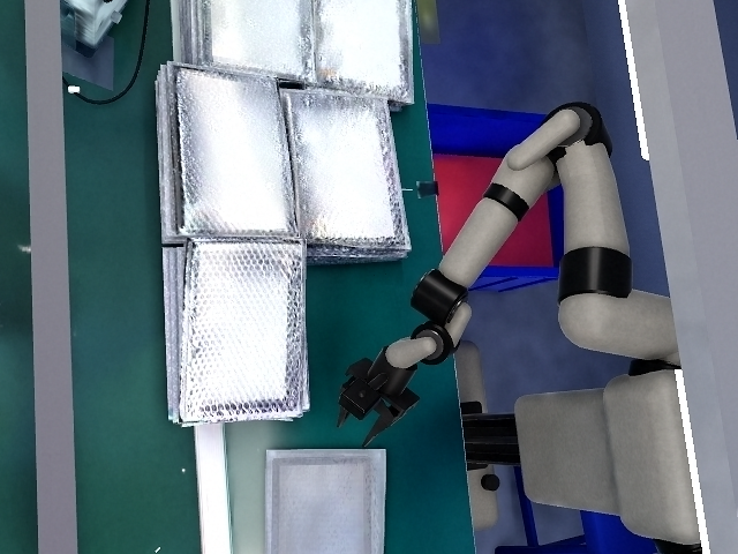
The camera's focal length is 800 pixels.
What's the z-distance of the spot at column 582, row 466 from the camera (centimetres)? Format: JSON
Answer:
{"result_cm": 111}
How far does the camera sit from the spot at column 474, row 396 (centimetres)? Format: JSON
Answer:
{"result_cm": 200}
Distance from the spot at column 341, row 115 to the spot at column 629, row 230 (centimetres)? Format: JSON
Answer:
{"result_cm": 145}
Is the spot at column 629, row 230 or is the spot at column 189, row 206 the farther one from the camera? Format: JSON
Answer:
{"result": "spot at column 629, row 230"}
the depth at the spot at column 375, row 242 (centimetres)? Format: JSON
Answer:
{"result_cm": 131}
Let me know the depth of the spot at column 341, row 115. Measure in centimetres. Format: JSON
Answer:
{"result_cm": 134}
